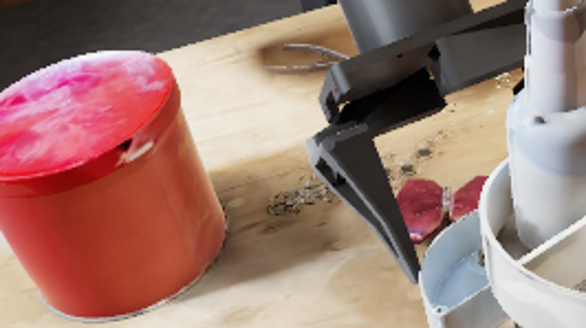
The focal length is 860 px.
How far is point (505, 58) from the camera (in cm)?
37.7
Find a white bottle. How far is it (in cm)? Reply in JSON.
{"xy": [562, 86], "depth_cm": 29.1}
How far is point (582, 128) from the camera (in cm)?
29.4
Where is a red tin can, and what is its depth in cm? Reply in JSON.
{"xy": [67, 247], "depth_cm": 50.3}
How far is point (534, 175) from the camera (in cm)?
31.0
